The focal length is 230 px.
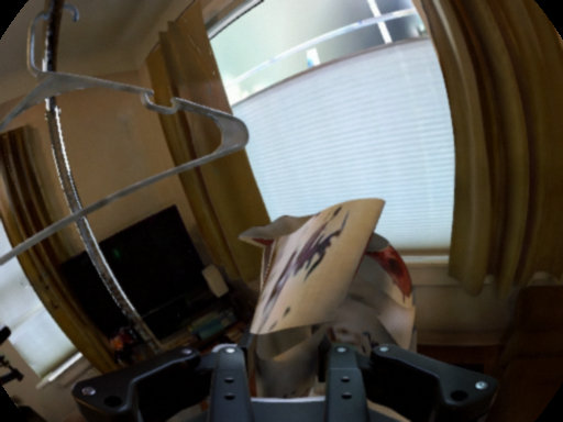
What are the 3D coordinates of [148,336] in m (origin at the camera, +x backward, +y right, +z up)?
(-0.353, -0.266, -0.253)

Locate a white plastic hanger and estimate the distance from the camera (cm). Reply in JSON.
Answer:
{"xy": [236, 134], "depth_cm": 26.3}

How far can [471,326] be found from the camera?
88.5cm

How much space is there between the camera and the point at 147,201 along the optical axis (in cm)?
171.1

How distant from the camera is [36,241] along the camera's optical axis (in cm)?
10.6

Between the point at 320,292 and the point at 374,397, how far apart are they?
5.7 cm

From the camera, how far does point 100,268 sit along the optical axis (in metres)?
0.301

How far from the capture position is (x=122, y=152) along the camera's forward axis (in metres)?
1.518

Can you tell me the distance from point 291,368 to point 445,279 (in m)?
1.109

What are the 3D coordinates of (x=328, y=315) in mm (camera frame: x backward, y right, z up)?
(-99, 22, -50)

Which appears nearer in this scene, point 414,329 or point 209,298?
point 414,329

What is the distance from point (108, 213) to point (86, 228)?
5.014ft

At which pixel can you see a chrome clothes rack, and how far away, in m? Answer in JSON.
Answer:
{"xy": [132, 314], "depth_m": 0.335}

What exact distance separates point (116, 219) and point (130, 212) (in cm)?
14.0

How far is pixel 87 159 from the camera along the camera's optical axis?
1.270 m

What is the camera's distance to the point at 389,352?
0.075 metres

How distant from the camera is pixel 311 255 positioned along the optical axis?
10.8 centimetres

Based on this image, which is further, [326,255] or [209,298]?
[209,298]

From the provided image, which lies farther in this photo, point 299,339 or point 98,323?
point 98,323
